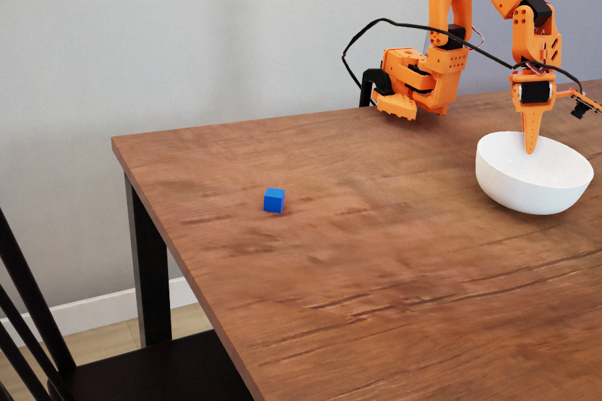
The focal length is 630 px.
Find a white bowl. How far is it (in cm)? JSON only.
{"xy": [563, 181], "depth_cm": 76.8}
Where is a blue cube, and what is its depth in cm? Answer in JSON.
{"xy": [272, 195], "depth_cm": 66.6}
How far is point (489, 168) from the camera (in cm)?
70.2
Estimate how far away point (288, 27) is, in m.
1.40
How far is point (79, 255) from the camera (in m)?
1.45
